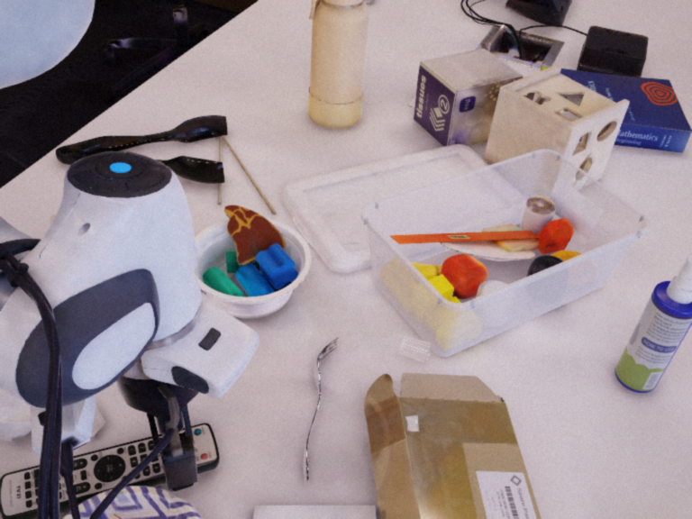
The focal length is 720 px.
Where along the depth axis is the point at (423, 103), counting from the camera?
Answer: Approximately 48.5 inches.
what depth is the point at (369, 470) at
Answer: Approximately 29.3 inches.
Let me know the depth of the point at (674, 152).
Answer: Approximately 49.3 inches.
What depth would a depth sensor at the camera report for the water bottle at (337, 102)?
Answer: Approximately 47.4 inches.
